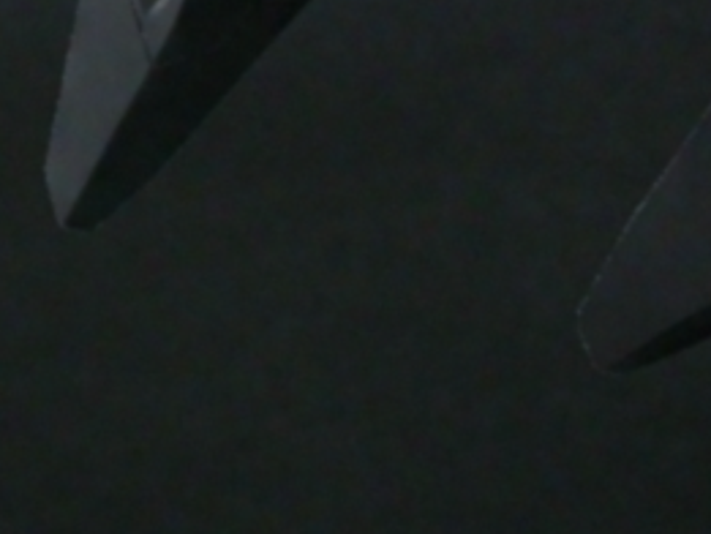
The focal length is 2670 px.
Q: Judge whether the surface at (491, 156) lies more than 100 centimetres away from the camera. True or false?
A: false
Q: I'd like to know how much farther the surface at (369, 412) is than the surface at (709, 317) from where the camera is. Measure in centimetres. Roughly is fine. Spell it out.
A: twenty-six centimetres
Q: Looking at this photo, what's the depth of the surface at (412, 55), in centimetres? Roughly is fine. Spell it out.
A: seventy-eight centimetres
